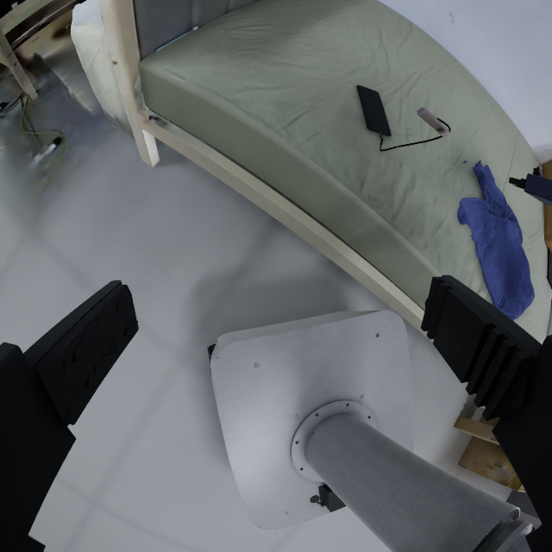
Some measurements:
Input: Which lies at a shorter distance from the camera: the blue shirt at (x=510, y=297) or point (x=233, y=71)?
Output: That would be point (x=233, y=71).
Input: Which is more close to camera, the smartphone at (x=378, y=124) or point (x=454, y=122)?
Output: Should be the smartphone at (x=378, y=124).
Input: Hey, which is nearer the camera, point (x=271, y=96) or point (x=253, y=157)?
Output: Point (x=271, y=96) is closest.
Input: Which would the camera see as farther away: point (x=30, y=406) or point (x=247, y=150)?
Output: Point (x=247, y=150).
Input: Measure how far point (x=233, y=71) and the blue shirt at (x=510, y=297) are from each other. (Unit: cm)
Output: approx 95.4 cm
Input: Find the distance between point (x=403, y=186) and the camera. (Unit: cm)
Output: Maybe 55.3 cm.
